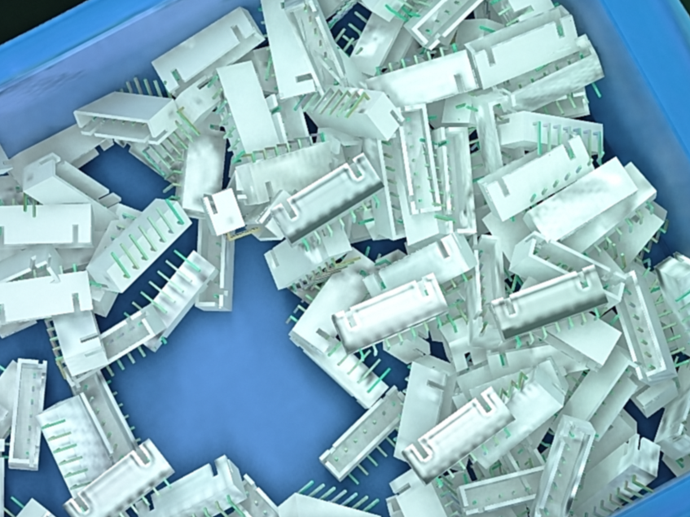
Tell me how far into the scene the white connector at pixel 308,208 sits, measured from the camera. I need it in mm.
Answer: 518 mm
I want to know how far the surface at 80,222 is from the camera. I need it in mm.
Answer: 537 mm
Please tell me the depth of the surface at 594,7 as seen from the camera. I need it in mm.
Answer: 513 mm
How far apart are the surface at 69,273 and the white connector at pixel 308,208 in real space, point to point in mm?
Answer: 50 mm
